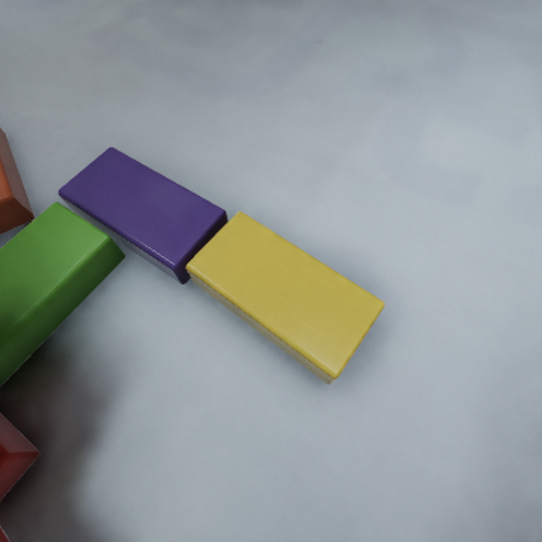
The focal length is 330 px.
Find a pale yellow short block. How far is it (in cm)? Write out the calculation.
Location: (241, 270)
Edge pixels: (214, 236), (359, 346)
Apparent size = sqrt((359 - 214)^2 + (346 - 236)^2) = 182 px
Real size: about 6.0 cm
Distance from the camera = focal length * real size / apparent size = 330 * 6.0 / 182 = 10.9 cm
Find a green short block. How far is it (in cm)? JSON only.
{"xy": [39, 291], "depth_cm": 10.7}
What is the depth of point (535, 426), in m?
0.100
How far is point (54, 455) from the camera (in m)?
0.100
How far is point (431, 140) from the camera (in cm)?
15.4
